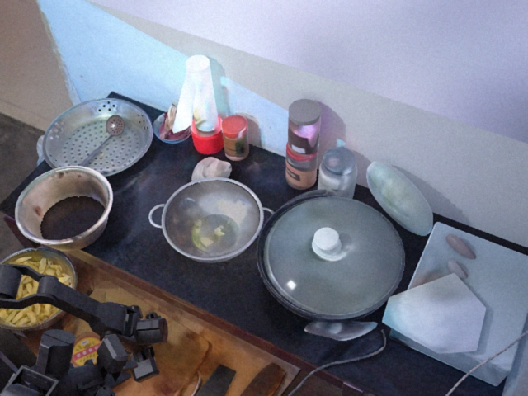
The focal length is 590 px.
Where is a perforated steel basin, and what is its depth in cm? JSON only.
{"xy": [89, 132], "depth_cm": 175.2}
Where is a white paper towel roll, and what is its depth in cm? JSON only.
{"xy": [197, 85], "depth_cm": 150.9}
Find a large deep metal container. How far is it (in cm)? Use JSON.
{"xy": [56, 207], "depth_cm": 158.2}
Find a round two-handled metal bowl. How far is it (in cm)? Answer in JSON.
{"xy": [183, 221], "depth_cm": 151.7}
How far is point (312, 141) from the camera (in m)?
1.456
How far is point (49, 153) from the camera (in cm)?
166.1
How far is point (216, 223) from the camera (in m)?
1.525
